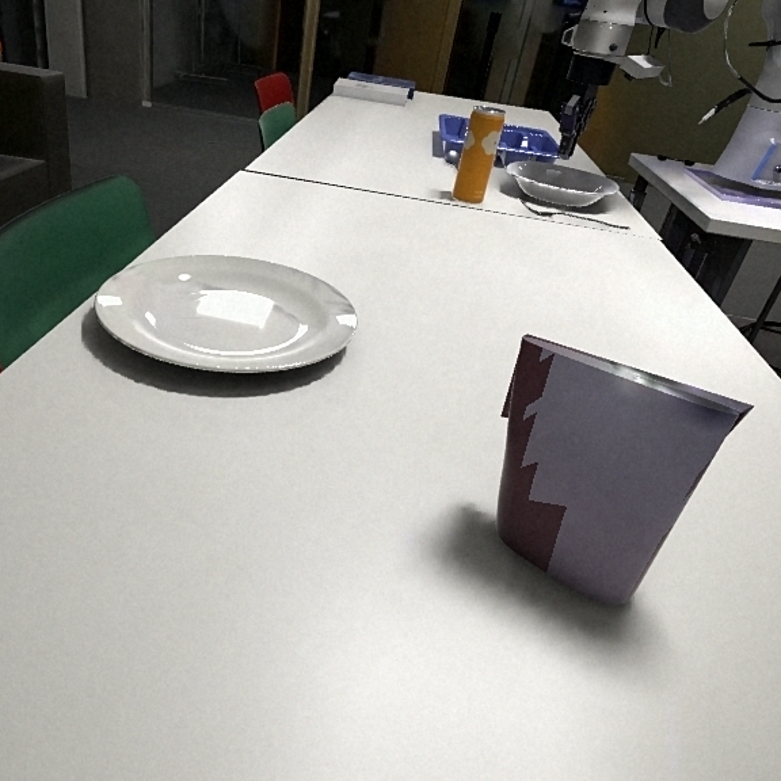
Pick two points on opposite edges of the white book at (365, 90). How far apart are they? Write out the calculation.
True span ≈ 23.4 cm
Edge pixels: (333, 86), (406, 97)
Apparent span = √((406 - 333)² + (97 - 86)²) = 74 px
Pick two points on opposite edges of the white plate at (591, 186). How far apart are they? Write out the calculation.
True span ≈ 18.7 cm
Edge pixels: (510, 174), (612, 195)
Apparent span = √((612 - 510)² + (195 - 174)²) = 104 px
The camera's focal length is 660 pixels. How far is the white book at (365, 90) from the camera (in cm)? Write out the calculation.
Depth = focal length × true span / apparent span = 660 × 23.4 / 74 = 208.7 cm
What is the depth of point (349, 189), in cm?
118.7
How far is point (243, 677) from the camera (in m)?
0.344
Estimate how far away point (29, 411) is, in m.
0.517
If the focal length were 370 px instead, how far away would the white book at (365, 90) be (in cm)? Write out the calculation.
Depth = focal length × true span / apparent span = 370 × 23.4 / 74 = 117.0 cm
